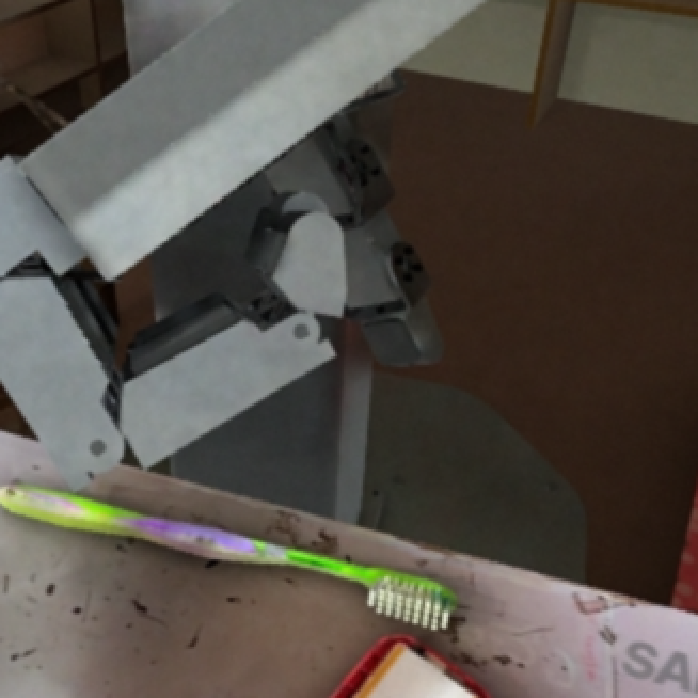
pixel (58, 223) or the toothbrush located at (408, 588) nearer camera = pixel (58, 223)
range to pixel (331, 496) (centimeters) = 65.9
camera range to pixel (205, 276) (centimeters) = 54.4
